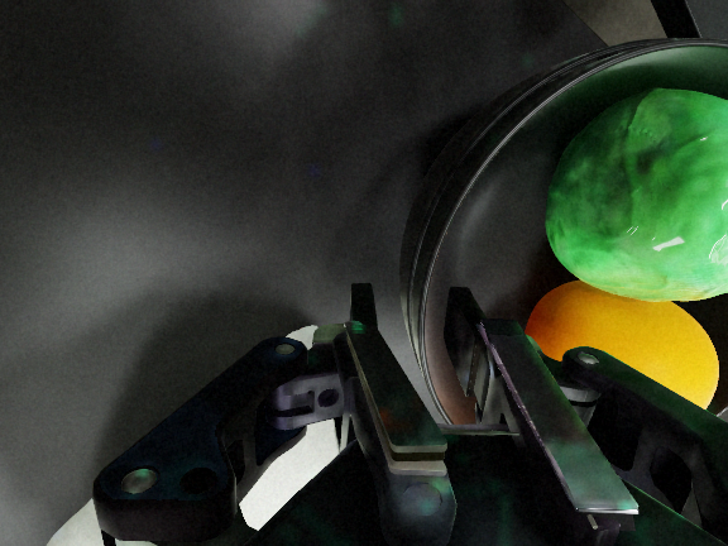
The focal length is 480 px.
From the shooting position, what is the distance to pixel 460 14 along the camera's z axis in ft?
0.67

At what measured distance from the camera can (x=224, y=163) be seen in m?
0.20

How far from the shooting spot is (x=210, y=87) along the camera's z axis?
0.19m

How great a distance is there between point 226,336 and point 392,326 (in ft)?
0.28

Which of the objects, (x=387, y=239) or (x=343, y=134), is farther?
(x=387, y=239)

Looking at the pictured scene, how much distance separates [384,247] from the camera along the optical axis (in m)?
0.24

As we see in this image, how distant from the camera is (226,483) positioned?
0.08 meters

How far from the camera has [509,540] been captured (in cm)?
7.9

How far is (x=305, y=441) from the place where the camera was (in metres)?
0.18

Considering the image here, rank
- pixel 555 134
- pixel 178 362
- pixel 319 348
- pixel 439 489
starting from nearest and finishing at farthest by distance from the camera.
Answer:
1. pixel 439 489
2. pixel 319 348
3. pixel 555 134
4. pixel 178 362

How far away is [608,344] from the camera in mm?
183

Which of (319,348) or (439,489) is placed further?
(319,348)

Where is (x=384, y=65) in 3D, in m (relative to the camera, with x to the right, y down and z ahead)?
(0.009, -0.088, 0.204)

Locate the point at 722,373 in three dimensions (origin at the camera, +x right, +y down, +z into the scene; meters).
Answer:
(0.163, 0.046, 0.221)

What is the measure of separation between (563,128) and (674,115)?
55 mm

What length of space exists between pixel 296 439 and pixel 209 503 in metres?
0.05

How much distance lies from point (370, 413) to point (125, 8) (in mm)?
174
